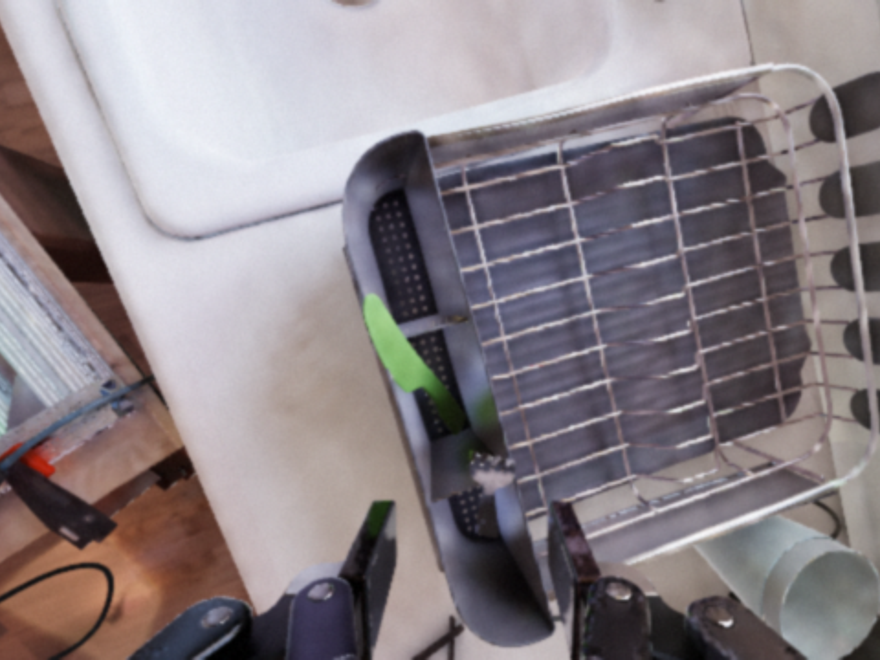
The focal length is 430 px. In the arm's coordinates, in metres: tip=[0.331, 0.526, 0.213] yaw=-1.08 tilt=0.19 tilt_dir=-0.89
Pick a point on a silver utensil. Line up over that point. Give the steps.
Silver utensil: at (483, 472)
Going straight down, the gripper lands at: (434, 403)
Offset right in the picture ≈ 0.023 m
Offset up in the picture ≈ -0.028 m
Picture right, in the arm's axes = (cos(yaw), sin(yaw)) = (cos(-1.08), sin(-1.08)) = (0.471, -0.882)
Picture up, in the arm's axes = (-sin(yaw), cos(yaw)) = (0.882, 0.471)
Move = offset right · picture right + offset up · picture up = 0.023 · (0.471, -0.882) + (-0.028) · (0.882, 0.471) = (-0.014, -0.033) m
Goal = tip + move = (0.331, 0.526) + (-0.014, -0.033) = (0.317, 0.493) m
Length of the move = √((-0.014)² + (-0.033)²) = 0.036 m
Lined up to begin with (within 0.02 m)? 0.036 ≥ 0.02, so no
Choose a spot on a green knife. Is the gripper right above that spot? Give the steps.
Green knife: at (393, 358)
Going straight down, the gripper lands at: (434, 403)
Offset right in the picture ≈ -0.025 m
Offset up in the picture ≈ 0.040 m
Picture right, in the arm's axes = (cos(yaw), sin(yaw)) = (cos(-1.08), sin(-1.08)) = (0.471, -0.882)
Picture up, in the arm's axes = (-sin(yaw), cos(yaw)) = (0.882, 0.471)
Move = offset right · picture right + offset up · picture up = -0.025 · (0.471, -0.882) + 0.040 · (0.882, 0.471) = (0.024, 0.041) m
Goal = tip + move = (0.331, 0.526) + (0.024, 0.041) = (0.355, 0.567) m
Length of the move = √(0.024² + 0.041²) = 0.048 m
Lined up (within 0.02 m)? 0.048 ≥ 0.02, so no
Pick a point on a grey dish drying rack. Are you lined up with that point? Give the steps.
Grey dish drying rack: at (569, 286)
Going straight down, the gripper lands at: (434, 403)
Offset right in the picture ≈ 0.126 m
Offset up in the picture ≈ 0.078 m
Picture right, in the arm's axes = (cos(yaw), sin(yaw)) = (cos(-1.08), sin(-1.08)) = (0.471, -0.882)
Picture up, in the arm's axes = (-sin(yaw), cos(yaw)) = (0.882, 0.471)
Move = offset right · picture right + offset up · picture up = 0.126 · (0.471, -0.882) + 0.078 · (0.882, 0.471) = (0.128, -0.074) m
Goal = tip + move = (0.331, 0.526) + (0.128, -0.074) = (0.459, 0.452) m
Length of the move = √(0.128² + (-0.074)²) = 0.148 m
Lined up (within 0.02 m)? 0.148 ≥ 0.02, so no
